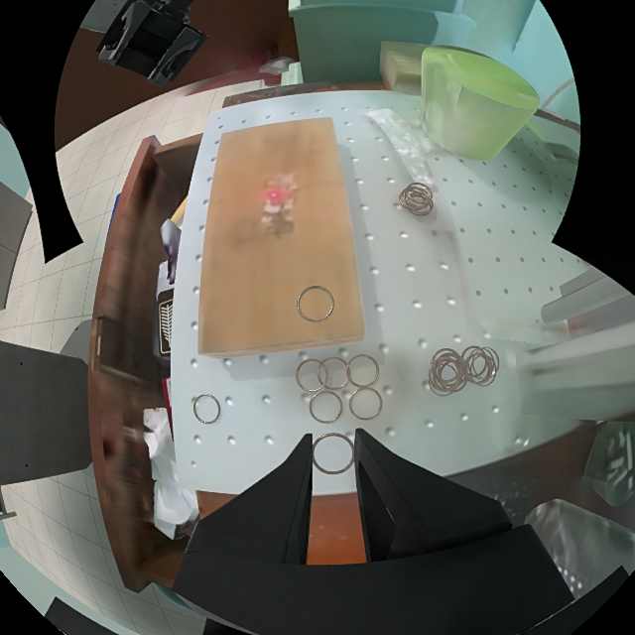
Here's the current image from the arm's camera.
Forward gap along the gripper's axis between gripper tips and the green plastic container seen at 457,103?
Estimated 3.3 in.
to point at the clear plastic bag seen at 407,142 how must the gripper move in left right and up down
Translate 2.8 in right and 7.0 in up.
Is the green plastic container found on the right side of the jaws from the camera's view? Answer yes or no.
Yes
